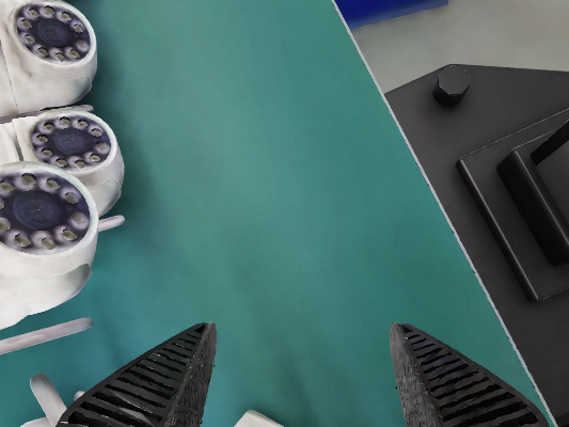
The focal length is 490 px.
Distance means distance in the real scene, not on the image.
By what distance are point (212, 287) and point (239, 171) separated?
93 millimetres

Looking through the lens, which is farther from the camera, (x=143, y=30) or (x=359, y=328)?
(x=143, y=30)

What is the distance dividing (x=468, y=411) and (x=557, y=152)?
57.8 centimetres

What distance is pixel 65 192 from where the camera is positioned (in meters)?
0.256

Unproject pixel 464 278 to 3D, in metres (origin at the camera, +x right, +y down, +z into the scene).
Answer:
(0.130, 0.047, 0.346)

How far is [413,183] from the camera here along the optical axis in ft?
1.196

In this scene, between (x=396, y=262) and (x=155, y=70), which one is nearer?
(x=396, y=262)

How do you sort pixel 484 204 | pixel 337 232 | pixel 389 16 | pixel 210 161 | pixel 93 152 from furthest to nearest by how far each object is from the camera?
1. pixel 389 16
2. pixel 484 204
3. pixel 210 161
4. pixel 337 232
5. pixel 93 152

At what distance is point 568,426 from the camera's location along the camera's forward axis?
2.692 ft

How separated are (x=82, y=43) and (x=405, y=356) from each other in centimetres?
34.4

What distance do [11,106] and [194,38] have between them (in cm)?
15.1

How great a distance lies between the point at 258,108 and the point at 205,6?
0.106 meters

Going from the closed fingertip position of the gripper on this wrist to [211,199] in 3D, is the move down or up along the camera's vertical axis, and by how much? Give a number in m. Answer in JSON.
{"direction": "up", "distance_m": 0.048}

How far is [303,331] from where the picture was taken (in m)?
0.354

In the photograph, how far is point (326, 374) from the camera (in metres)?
0.346

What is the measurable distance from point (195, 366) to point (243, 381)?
23.1 cm

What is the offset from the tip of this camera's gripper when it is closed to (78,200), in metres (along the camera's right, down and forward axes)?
(-0.114, -0.044, 0.093)

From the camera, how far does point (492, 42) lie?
111.9cm

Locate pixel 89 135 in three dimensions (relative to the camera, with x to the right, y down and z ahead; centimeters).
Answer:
(-13.6, -5.5, 34.4)

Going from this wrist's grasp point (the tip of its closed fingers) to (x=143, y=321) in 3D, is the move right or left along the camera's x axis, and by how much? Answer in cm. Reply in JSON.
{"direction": "left", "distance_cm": 11.3}

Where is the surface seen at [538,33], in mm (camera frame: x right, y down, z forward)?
(592, -419, 1108)

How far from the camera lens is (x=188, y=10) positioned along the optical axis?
0.421 meters

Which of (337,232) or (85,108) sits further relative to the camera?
(85,108)

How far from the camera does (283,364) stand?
1.153 ft

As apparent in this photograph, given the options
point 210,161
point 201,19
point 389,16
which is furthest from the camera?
point 389,16

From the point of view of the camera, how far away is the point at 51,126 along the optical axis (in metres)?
0.340

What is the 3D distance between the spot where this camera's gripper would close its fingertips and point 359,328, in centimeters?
19.5
